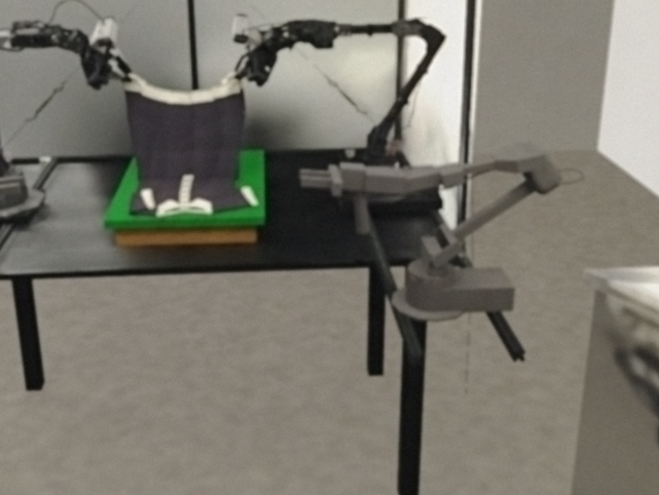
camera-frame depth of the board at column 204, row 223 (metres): 1.9
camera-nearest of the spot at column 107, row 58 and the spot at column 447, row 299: spot at column 447, row 299
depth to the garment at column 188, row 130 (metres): 2.1
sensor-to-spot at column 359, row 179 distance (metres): 1.5
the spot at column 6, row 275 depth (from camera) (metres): 1.8
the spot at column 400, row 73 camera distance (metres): 2.4
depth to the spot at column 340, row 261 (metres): 1.8
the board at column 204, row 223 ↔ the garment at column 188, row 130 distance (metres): 0.4
